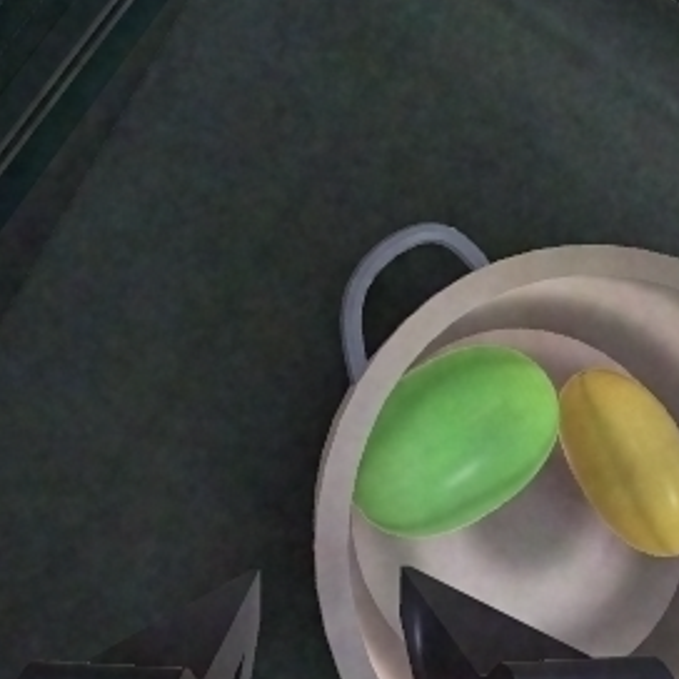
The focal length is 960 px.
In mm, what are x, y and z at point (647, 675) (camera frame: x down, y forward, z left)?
(40, 120, -37)

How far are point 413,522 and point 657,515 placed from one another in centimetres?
5.7

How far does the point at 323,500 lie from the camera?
0.643 ft

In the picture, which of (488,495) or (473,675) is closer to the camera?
(473,675)

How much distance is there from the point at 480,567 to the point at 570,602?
0.026m

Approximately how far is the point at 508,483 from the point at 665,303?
0.189 ft

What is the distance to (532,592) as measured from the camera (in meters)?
0.256

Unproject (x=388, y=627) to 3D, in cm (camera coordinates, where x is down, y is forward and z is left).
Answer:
(7.2, 24.8, -1.2)

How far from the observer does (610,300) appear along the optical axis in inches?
9.57

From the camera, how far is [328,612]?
0.196 metres

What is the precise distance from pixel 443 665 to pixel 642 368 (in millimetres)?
131

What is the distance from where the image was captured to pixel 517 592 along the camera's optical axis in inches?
10.05

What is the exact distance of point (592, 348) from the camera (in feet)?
0.854

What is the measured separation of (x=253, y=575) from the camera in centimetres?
17.7

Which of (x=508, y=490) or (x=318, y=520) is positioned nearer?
(x=318, y=520)

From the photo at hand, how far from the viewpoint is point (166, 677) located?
0.117m

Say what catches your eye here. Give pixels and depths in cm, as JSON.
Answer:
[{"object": "yellow toy food", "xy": [617, 465], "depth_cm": 22.7}]

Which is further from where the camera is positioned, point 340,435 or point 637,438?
point 637,438
